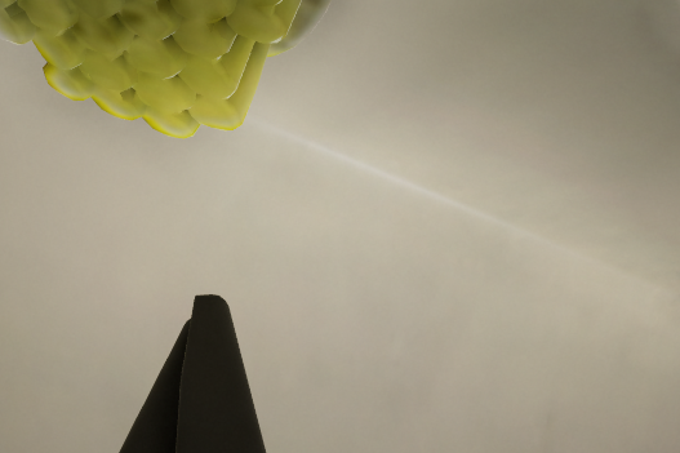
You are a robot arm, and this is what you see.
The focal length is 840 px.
(1) Is the spot at pixel column 238, row 232 at a distance of less than 20 centimeters from the tips of the gripper fingers? (Y/N)
Solution: Y
(2) In order to align with the spot at pixel column 678, row 105, should the arm translate left or right?
Solution: right
(3) Along the approach axis only, how far from the fingertips to the spot at pixel column 576, row 67 in centimetres?
Solution: 10.0 centimeters
(4) State the lateral offset of the spot at pixel column 576, row 67 with respect to the gripper tips. (in centimetres)
Solution: 7.7 centimeters to the right
(5) The spot at pixel column 678, row 105: how far in front of the fingers, along the direction the hand points in centimetres?
Solution: 10.0 centimeters
